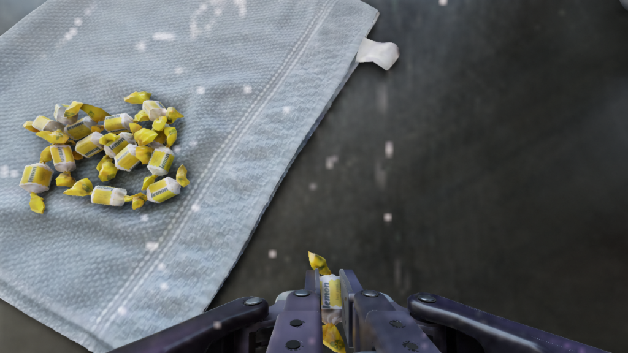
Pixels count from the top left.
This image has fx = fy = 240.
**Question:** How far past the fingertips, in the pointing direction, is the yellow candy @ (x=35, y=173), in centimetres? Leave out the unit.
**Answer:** 5.6

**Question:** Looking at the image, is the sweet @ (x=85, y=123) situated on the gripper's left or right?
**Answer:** left

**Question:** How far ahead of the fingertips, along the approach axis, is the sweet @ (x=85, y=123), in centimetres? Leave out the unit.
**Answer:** 6.8

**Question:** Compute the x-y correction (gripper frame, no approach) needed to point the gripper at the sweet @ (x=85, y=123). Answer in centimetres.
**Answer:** left: 20.9, up: 11.6

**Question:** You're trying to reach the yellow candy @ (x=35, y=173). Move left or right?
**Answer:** left

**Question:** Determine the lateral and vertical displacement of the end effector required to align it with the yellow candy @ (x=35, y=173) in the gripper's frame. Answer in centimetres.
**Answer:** left: 23.4, up: 7.1

